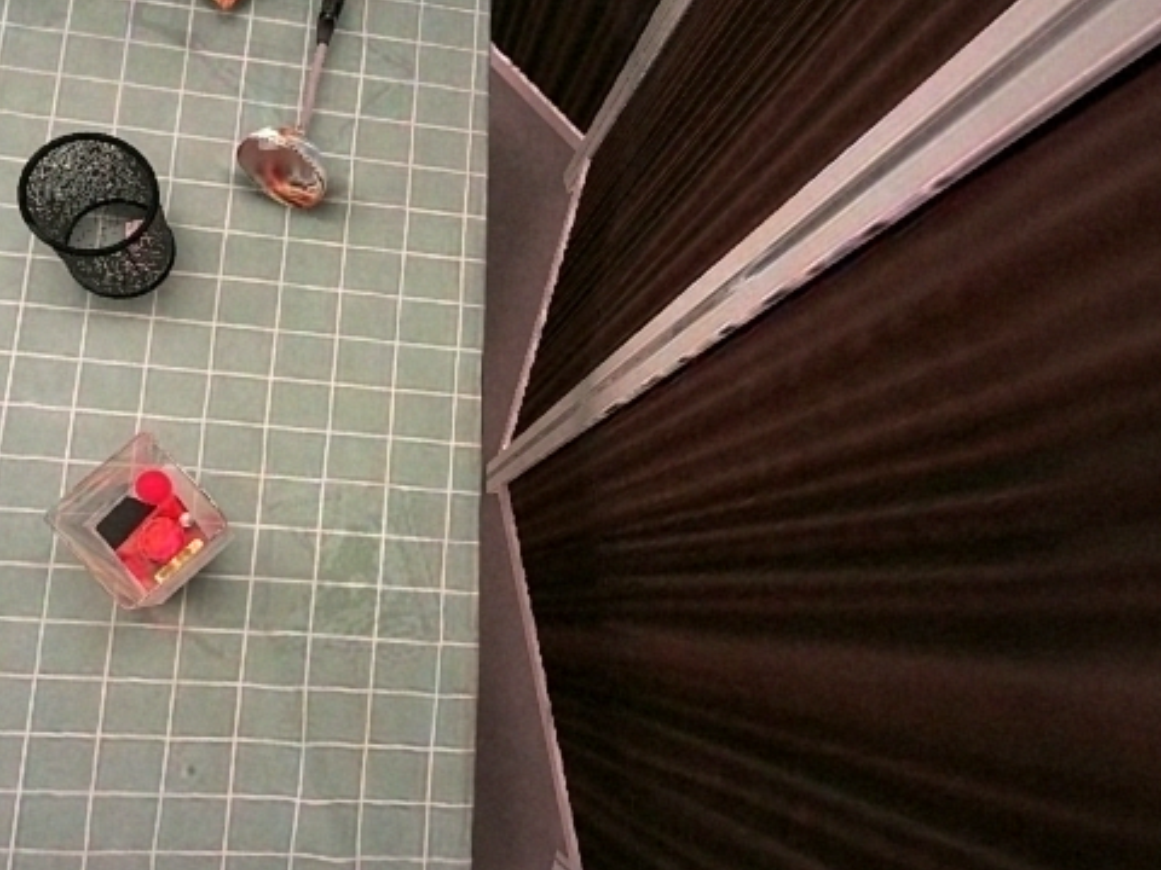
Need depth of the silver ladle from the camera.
70.3 cm
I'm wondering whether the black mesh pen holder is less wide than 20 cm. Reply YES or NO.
YES
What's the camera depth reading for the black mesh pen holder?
59.3 cm
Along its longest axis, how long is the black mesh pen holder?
12.5 cm
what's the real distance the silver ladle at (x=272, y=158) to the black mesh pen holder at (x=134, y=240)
15.9 cm
